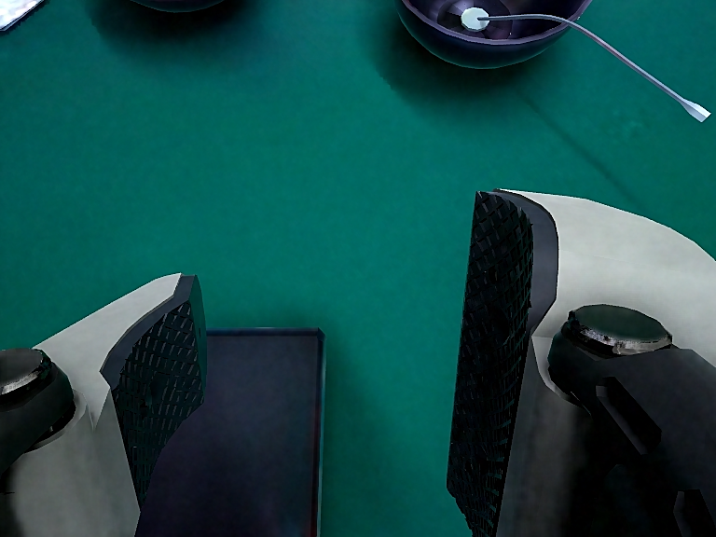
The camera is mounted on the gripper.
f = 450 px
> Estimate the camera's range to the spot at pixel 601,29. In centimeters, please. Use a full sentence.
The spot at pixel 601,29 lies at roughly 19.6 centimetres from the camera.
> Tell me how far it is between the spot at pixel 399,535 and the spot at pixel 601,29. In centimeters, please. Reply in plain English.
Straight-line distance, the spot at pixel 399,535 to the spot at pixel 601,29: 21.8 centimetres.
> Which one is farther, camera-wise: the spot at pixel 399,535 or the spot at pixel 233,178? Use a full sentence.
From the camera's viewpoint, the farther of the spot at pixel 399,535 and the spot at pixel 233,178 is the spot at pixel 233,178.
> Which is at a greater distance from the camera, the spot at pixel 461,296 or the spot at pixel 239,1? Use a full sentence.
Of the spot at pixel 461,296 and the spot at pixel 239,1, the one farther from the camera is the spot at pixel 239,1.
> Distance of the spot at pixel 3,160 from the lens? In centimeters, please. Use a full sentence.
The spot at pixel 3,160 has a depth from the camera of 17.9 centimetres.
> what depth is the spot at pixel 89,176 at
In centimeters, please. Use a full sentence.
The distance between the lens and the spot at pixel 89,176 is 17.7 centimetres.
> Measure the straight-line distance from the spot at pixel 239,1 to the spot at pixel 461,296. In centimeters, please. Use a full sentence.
The distance separating the spot at pixel 239,1 and the spot at pixel 461,296 is roughly 16.5 centimetres.
